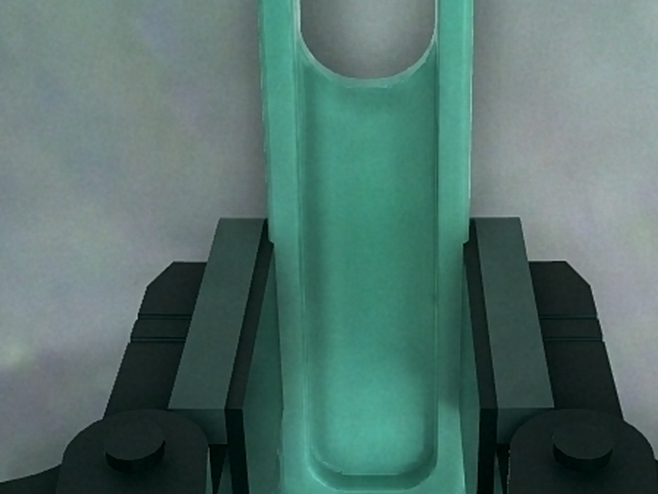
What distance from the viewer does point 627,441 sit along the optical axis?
10.9 centimetres

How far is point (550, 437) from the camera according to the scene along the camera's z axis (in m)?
0.110

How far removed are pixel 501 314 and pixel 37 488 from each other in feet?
0.152

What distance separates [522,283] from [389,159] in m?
0.019

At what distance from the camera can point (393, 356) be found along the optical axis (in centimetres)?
15.1

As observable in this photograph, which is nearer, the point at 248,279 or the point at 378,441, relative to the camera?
the point at 248,279

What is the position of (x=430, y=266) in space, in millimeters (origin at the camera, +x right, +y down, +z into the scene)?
(11, 2, 144)

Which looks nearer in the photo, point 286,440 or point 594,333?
point 594,333

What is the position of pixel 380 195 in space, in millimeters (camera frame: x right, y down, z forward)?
(5, -5, 140)

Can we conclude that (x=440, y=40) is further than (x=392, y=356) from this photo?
No

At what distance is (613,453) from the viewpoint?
4.24 inches

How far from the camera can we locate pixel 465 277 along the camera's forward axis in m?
0.136

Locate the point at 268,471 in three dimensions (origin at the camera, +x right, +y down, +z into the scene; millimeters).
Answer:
(-6, 23, 137)

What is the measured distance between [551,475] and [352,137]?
0.151 feet

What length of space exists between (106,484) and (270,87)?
4.4 centimetres

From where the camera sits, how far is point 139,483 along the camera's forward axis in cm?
10.7

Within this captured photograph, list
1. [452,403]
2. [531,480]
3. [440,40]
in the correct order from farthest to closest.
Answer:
[452,403] > [440,40] > [531,480]

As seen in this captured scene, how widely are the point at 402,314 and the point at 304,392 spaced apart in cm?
1.5

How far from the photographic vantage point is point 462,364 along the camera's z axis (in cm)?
14.2

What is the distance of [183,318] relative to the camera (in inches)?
5.38

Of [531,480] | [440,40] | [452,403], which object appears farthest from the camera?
[452,403]

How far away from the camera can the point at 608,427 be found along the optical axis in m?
0.111
